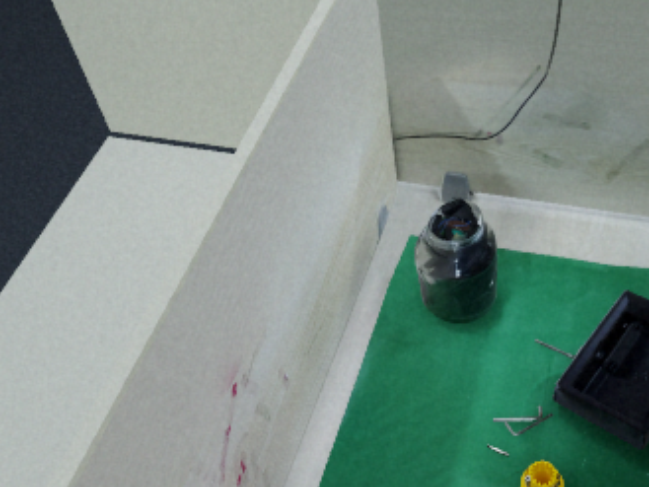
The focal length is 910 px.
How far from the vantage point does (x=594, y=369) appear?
1170mm

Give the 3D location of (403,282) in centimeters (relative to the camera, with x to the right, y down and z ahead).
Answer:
(11.7, 5.7, 133.2)

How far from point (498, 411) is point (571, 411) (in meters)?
0.090

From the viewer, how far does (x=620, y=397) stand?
1.141 m

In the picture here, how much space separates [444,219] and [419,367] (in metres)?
0.208

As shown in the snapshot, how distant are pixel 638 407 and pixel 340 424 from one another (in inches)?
14.69

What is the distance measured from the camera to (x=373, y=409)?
1.206 metres

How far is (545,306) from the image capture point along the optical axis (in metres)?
1.266

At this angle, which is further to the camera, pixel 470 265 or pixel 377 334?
pixel 377 334

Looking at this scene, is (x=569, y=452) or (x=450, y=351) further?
(x=450, y=351)

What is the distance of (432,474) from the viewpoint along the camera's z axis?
1.135 meters

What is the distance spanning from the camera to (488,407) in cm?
118.2

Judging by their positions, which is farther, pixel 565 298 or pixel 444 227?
pixel 565 298

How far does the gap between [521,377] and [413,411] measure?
149mm

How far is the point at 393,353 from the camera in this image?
1256 millimetres

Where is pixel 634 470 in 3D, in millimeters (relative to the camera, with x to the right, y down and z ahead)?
(370, 270, 1098)

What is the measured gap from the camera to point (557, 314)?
4.116 feet
